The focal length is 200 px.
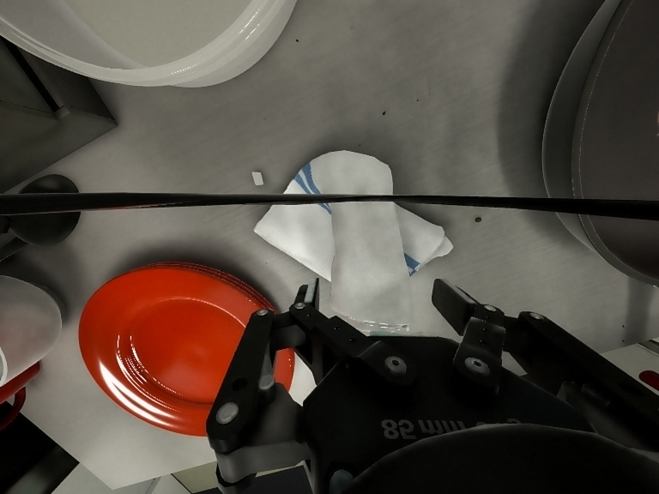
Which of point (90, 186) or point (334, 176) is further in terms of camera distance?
point (90, 186)

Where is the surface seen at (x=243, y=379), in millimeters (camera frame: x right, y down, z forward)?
(-29, 45, 69)

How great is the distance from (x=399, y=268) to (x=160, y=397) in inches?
14.45

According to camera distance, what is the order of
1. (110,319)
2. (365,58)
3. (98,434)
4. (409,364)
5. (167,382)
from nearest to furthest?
(409,364)
(365,58)
(110,319)
(167,382)
(98,434)

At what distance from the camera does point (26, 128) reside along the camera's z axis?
0.525 feet

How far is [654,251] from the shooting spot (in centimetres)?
21.6

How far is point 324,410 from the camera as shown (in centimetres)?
6.0

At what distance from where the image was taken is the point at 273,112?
0.20 m

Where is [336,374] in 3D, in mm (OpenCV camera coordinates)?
(3, 45, 72)

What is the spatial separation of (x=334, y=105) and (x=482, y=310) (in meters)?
0.21

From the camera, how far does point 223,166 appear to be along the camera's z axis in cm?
21.4

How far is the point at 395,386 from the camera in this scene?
0.06 metres

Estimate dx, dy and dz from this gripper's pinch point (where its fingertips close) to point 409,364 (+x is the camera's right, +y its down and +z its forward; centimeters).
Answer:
(-0.9, 0.9, -10.2)

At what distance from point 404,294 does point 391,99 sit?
0.596 feet

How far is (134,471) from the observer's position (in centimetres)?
37.0

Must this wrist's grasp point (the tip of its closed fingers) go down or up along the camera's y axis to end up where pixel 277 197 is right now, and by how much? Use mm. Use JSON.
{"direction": "up", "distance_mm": 38}

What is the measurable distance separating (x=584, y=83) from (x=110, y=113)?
15.56 inches

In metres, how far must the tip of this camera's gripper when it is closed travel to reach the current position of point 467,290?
0.16

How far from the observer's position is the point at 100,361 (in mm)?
254

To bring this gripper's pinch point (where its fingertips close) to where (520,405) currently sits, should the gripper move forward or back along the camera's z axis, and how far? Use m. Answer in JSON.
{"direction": "back", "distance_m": 0.106}

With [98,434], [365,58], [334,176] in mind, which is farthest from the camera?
[98,434]

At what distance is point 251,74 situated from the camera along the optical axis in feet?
0.62

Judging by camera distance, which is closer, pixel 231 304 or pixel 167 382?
pixel 231 304

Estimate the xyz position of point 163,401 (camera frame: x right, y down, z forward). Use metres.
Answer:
(-0.229, 0.213, 0.280)

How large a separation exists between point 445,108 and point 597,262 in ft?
0.83

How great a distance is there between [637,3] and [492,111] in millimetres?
123

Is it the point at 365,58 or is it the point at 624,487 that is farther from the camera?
the point at 365,58
